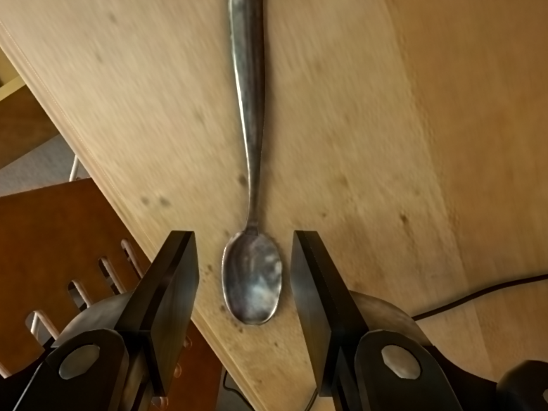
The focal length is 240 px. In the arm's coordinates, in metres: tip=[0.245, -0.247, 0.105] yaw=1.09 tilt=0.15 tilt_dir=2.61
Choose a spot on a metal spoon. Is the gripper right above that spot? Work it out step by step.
Metal spoon: pixel (259, 279)
Going straight down, the gripper lands at: (245, 201)
Gap right in the image ≈ 0.009 m
Gap up in the image ≈ -0.053 m
Image right, in the arm's axes = (cos(yaw), sin(yaw)) = (cos(1.09), sin(1.09)) = (0.462, 0.887)
Image up, in the arm's axes = (-sin(yaw), cos(yaw)) = (-0.887, 0.462)
Move = gap right * image right + gap up * image up = 0.009 * (0.462, 0.887) + (-0.053) * (-0.887, 0.462) = (0.051, -0.017) m
New position = tip + move = (0.245, -0.247) + (0.051, -0.017) = (0.296, -0.264) m
Length of the move = sqrt(0.051^2 + (-0.017)^2) = 0.054 m
Lined up (within 0.02 m)? 0.054 >= 0.02, so no
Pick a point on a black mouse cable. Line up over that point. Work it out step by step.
Black mouse cable: pixel (516, 283)
Going straight down, the gripper lands at: (245, 201)
Gap right in the image ≈ 0.185 m
Gap up in the image ≈ -0.058 m
Image right, in the arm's axes = (cos(yaw), sin(yaw)) = (cos(1.09), sin(1.09)) = (0.462, 0.887)
Image up, in the arm's axes = (-sin(yaw), cos(yaw)) = (-0.887, 0.462)
Move = gap right * image right + gap up * image up = 0.185 * (0.462, 0.887) + (-0.058) * (-0.887, 0.462) = (0.137, 0.137) m
New position = tip + move = (0.245, -0.247) + (0.137, 0.137) = (0.382, -0.110) m
Length of the move = sqrt(0.137^2 + 0.137^2) = 0.194 m
Already lined up (within 0.02 m)? 0.194 >= 0.02, so no
